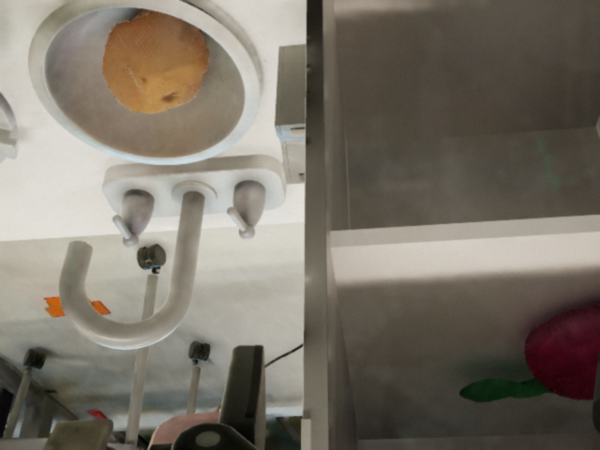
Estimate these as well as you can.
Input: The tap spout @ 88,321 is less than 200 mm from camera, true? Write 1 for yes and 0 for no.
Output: 0
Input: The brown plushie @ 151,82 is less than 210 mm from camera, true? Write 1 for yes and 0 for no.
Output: 0
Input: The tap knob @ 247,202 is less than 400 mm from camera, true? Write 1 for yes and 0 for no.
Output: 0
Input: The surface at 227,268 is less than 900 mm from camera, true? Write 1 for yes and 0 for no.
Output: 0
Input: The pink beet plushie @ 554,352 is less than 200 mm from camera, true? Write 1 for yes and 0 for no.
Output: 0
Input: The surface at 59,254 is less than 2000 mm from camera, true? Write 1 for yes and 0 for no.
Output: 1
